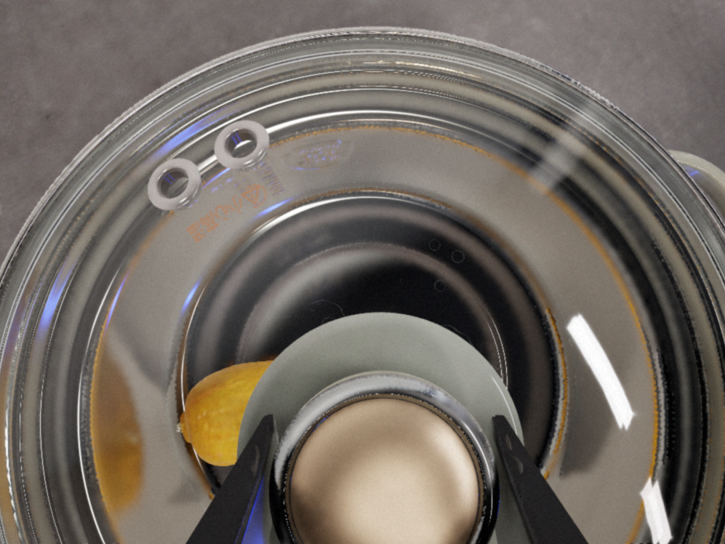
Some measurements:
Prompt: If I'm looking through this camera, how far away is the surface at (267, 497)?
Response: 0.111 m

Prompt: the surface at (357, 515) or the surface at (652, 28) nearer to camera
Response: The surface at (357, 515)

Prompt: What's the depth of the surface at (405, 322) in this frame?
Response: 0.133 m

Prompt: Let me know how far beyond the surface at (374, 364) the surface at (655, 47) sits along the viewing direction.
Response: 0.194 m

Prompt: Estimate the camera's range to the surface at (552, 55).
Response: 0.324 m

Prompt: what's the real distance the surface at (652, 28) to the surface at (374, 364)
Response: 0.311 m

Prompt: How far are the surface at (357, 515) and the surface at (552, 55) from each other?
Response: 0.306 m

